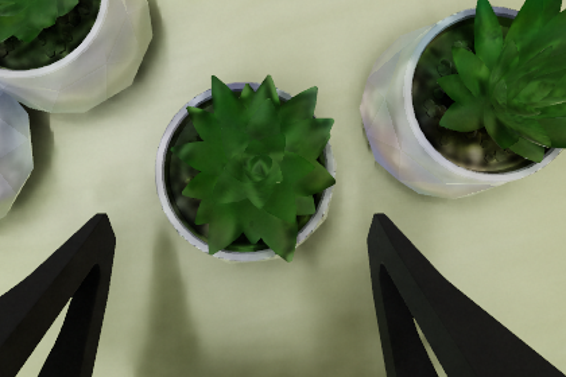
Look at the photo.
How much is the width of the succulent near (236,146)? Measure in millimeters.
56 mm

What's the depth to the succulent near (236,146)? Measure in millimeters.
118 mm

